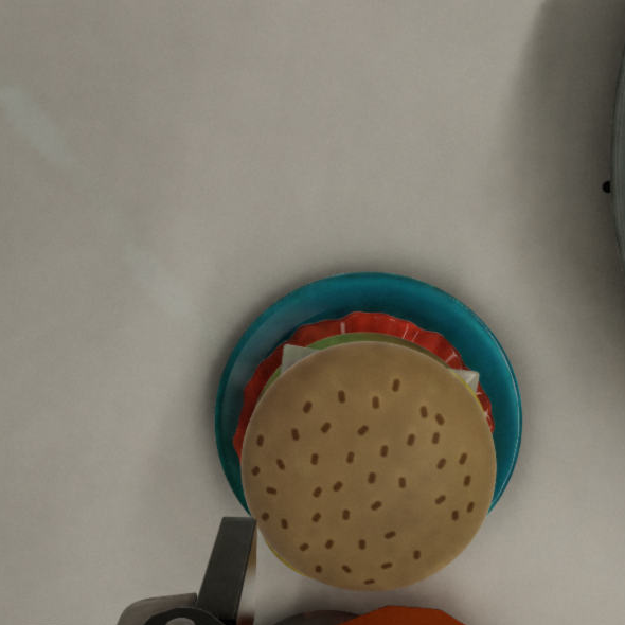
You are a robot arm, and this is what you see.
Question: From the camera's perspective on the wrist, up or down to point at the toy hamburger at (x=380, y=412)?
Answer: up

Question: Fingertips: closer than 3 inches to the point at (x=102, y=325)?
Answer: no

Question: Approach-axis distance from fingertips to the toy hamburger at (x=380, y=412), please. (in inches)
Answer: 1.0

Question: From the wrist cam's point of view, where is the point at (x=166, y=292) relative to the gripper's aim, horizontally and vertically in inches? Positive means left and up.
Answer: (+3.2, +1.6)

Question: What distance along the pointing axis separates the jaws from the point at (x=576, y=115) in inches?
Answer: 3.7

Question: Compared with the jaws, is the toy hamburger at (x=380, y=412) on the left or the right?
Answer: left

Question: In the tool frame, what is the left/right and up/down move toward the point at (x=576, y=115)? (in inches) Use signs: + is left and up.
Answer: (-1.9, +3.8)

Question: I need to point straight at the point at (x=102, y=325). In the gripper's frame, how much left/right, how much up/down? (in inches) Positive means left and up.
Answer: (+4.1, +1.1)

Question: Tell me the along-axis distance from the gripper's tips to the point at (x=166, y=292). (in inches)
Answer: 3.8

